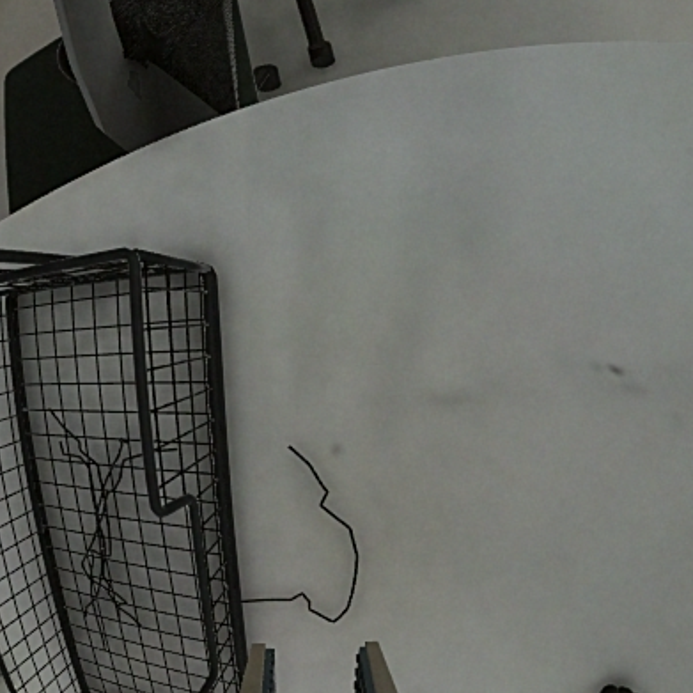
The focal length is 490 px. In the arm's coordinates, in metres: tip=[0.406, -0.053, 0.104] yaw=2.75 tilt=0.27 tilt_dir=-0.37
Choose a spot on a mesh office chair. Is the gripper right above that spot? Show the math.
Mesh office chair: pixel (124, 101)
Spot straight below the gripper: (346, 583)
Error right in the image ≈ -0.146 m
Error up in the image ≈ 0.246 m
Image right, in the arm's axes = (cos(yaw), sin(yaw)) = (cos(2.75), sin(2.75)) = (-0.924, 0.382)
Image up, in the arm's axes = (-sin(yaw), cos(yaw)) = (-0.382, -0.924)
Move = error right × image right + error up × image up = -0.146 × (-0.924, 0.382) + 0.246 × (-0.382, -0.924) = (0.041, -0.283) m
Target = tip + move = (0.406, -0.053) + (0.041, -0.283) = (0.447, -0.336) m
Length of the move = √(0.041² + (-0.283)²) = 0.286 m
Lined up (within 0.02 m)? 0.286 ≥ 0.02, so no
